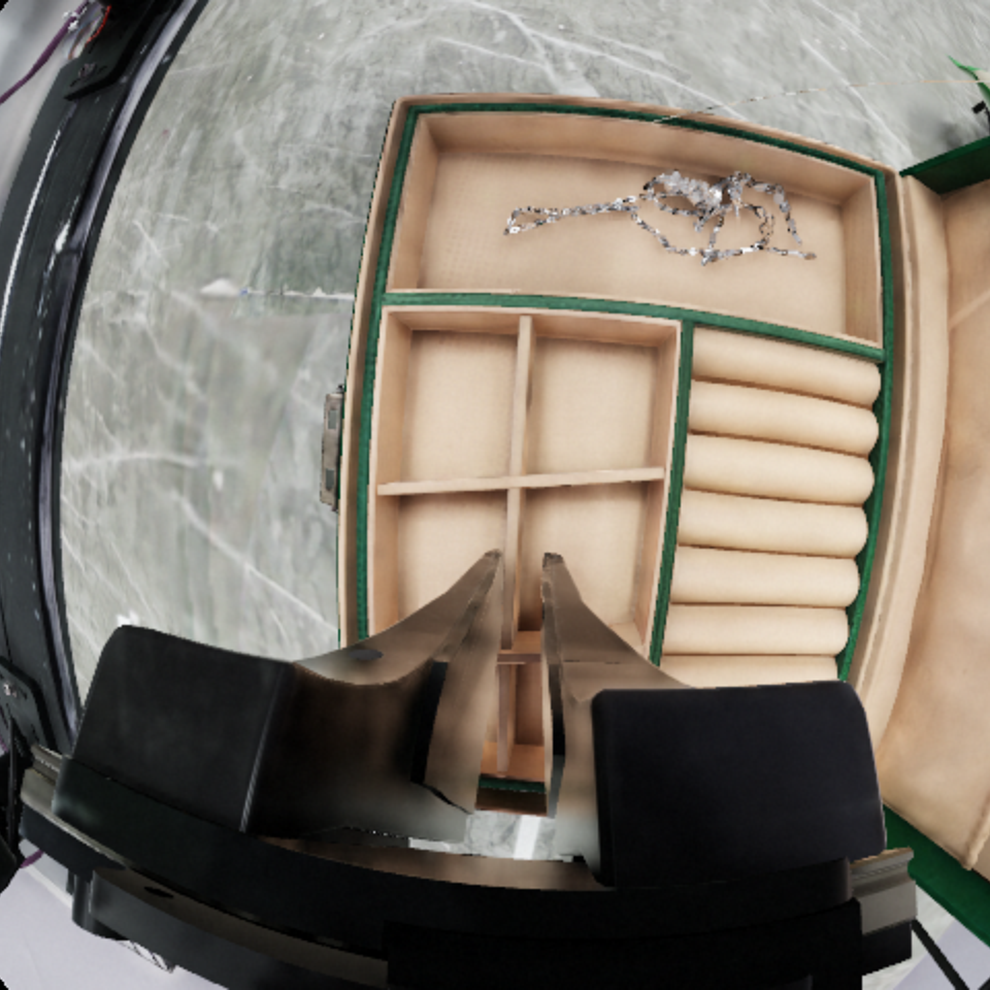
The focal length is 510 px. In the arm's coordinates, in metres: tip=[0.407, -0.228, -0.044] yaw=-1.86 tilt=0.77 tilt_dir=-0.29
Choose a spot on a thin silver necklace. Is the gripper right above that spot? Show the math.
Thin silver necklace: at (698, 190)
Going straight down, the gripper lands at: (529, 526)
Error right in the image ≈ 0.048 m
Error up in the image ≈ 0.109 m
Image right, in the arm's axes = (cos(yaw), sin(yaw)) = (cos(-1.86), sin(-1.86)) = (-0.285, -0.958)
Image up, in the arm's axes = (-sin(yaw), cos(yaw)) = (0.958, -0.285)
Move = error right * image right + error up * image up = 0.048 * (-0.285, -0.958) + 0.109 * (0.958, -0.285) = (0.091, -0.077) m
Target = tip + move = (0.407, -0.228) + (0.091, -0.077) = (0.498, -0.305) m
Distance to move = sqrt(0.091^2 + (-0.077)^2) = 0.119 m
Lined up (within 0.02 m)? 0.119 >= 0.02, so no
